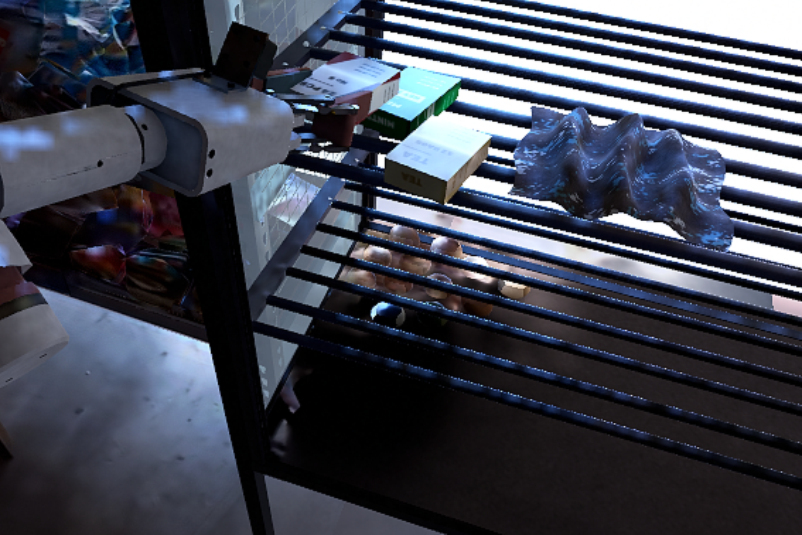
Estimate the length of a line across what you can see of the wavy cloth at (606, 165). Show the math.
Physical span: about 16.8 cm
Edges: (519, 144), (719, 192)
Span in the image = sqrt((719 - 519)^2 + (192 - 144)^2) = 206 px
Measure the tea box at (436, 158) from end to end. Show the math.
Physical span: about 6.4 cm
Edges: (399, 144), (472, 172)
Span in the image = sqrt((472 - 399)^2 + (172 - 144)^2) = 78 px
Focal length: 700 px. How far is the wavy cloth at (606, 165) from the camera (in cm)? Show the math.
Distance from the camera = focal length * physical span / span in the image = 700 * 16.8 / 206 = 57.1 cm
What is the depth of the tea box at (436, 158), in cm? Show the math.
Distance from the camera = focal length * physical span / span in the image = 700 * 6.4 / 78 = 57.4 cm
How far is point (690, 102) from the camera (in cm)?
70.9
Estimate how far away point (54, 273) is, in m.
1.176
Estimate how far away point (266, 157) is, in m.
0.413
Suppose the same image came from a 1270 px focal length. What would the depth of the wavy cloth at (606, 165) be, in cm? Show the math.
Distance from the camera = focal length * physical span / span in the image = 1270 * 16.8 / 206 = 103.6 cm
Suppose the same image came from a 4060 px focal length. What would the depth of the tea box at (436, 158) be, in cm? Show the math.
Distance from the camera = focal length * physical span / span in the image = 4060 * 6.4 / 78 = 333.1 cm
